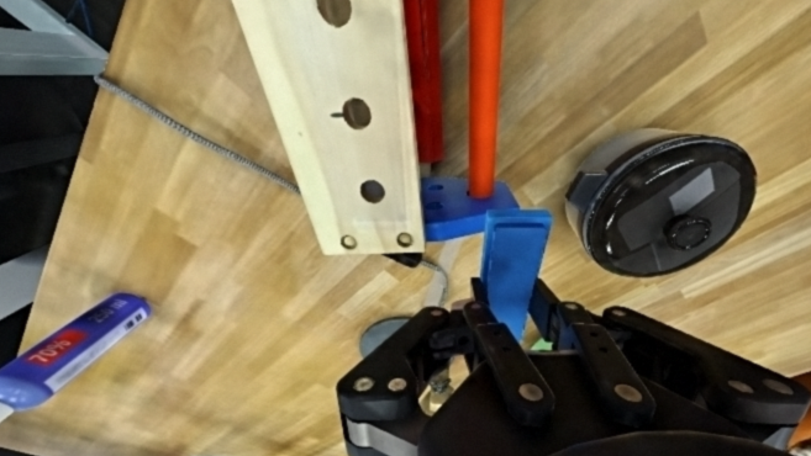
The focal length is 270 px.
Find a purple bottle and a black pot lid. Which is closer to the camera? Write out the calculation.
Purple bottle: pixel (56, 364), depth ~ 29.1 cm
Black pot lid: pixel (700, 212), depth ~ 21.0 cm
Compare the depths: 21.0 < 29.1
Closer to the camera: black pot lid
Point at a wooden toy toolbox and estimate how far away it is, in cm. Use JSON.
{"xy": [345, 163], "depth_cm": 15.1}
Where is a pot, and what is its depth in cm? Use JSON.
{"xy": [600, 165], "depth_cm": 23.5}
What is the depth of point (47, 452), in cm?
68.1
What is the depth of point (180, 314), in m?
0.394
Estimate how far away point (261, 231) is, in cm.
31.4
